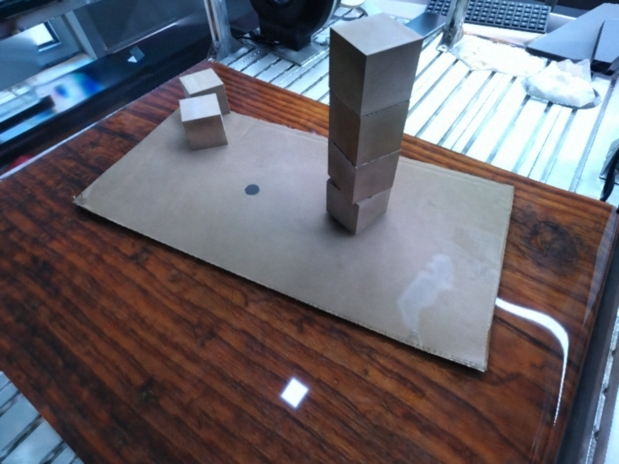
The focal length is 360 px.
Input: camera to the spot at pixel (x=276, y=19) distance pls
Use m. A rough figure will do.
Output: 0.76
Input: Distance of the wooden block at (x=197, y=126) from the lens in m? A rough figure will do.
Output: 0.55
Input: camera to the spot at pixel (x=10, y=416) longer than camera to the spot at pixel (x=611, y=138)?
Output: No.
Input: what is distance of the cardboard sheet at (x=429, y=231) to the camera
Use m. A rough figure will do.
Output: 0.48
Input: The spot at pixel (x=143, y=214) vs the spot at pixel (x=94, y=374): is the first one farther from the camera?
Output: Yes.
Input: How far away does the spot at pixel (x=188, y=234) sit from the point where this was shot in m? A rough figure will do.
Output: 0.49
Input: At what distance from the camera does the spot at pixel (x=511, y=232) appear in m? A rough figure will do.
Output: 0.48
